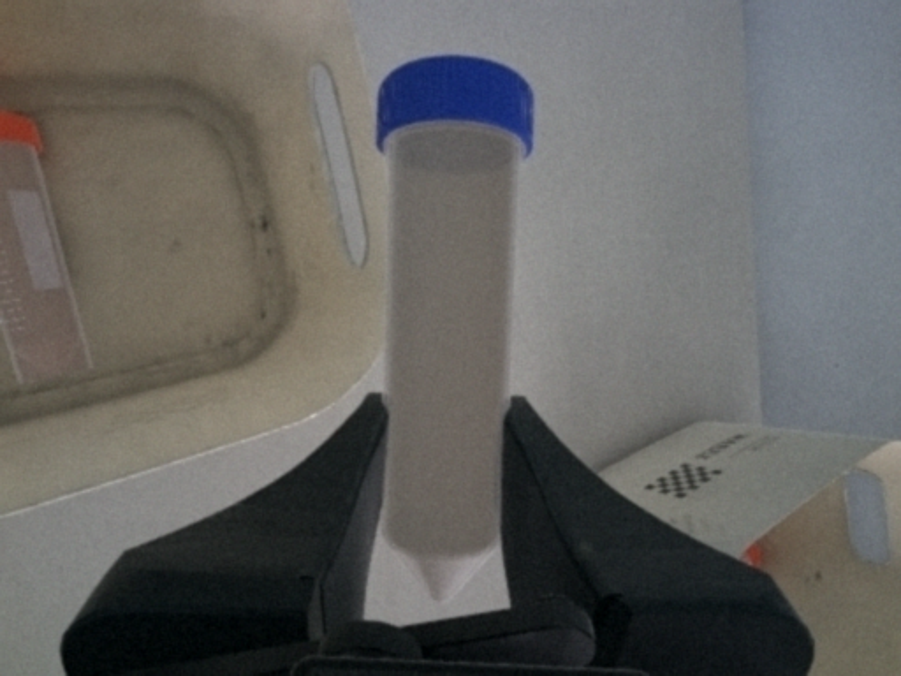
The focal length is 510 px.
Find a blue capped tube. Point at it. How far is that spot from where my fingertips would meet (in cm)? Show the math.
Where the fingertips would meet: at (444, 428), depth ≈ 12.4 cm
Blue capped tube: at (454, 381), depth ≈ 10.2 cm
Forward = object depth − fingertip depth = 10.2 − 12.4 = -2.2 cm
Right of the fingertips ≈ 0.2 cm
Down from the fingertips ≈ -1.3 cm
Straight-line distance = √(forward² + right² + down²) = √((-2.2)² + 0.2² + (-1.3)²) = 2.6 cm
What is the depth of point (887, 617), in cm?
39.3
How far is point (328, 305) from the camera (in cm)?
24.2
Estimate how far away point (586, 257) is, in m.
0.409
